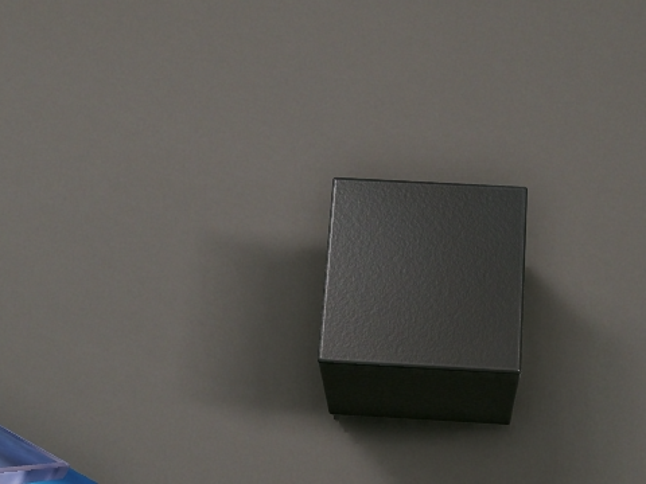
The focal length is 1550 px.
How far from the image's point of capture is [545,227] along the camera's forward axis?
1.016 feet

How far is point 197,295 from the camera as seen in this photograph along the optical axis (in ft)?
1.014

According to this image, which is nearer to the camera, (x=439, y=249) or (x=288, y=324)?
(x=439, y=249)

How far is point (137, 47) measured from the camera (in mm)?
330

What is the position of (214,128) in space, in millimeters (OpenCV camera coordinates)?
(-22, -24, 322)

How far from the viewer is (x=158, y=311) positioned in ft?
1.011

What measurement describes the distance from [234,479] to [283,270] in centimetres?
4.3

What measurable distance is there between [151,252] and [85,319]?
1.9 centimetres

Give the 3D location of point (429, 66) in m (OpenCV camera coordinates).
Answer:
(0.022, -0.037, 0.324)

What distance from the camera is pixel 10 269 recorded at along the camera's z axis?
313 millimetres

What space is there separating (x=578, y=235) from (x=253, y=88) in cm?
7.4

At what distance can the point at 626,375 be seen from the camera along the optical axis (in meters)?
0.298

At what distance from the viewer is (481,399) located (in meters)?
0.280

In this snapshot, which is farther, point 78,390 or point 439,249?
point 78,390

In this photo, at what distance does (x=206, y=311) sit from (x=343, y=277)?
0.046m

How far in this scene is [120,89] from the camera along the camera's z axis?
327mm

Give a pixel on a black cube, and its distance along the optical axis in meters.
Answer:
(423, 324), 0.267 meters

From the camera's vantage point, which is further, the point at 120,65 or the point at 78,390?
the point at 120,65
